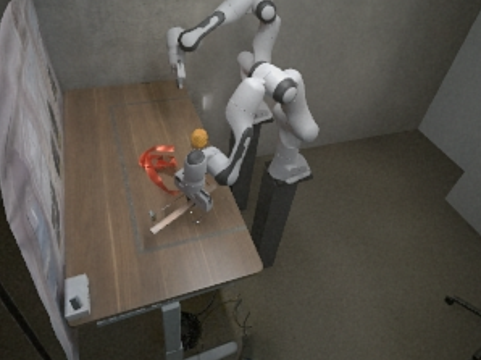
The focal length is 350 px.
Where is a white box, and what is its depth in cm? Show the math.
Location: (79, 302)
Edges: (77, 276), (77, 319)
Span in pixels = 319 - 276 = 43 px
Physical span ≈ 14.6 cm
Distance from the camera = focal length · physical span / span in pixels = 350 · 14.6 / 43 = 118.8 cm
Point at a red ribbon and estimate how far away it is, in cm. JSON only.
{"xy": [155, 149], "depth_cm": 187.4}
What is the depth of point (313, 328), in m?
2.139
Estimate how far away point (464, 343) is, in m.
2.182
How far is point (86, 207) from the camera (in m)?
1.561
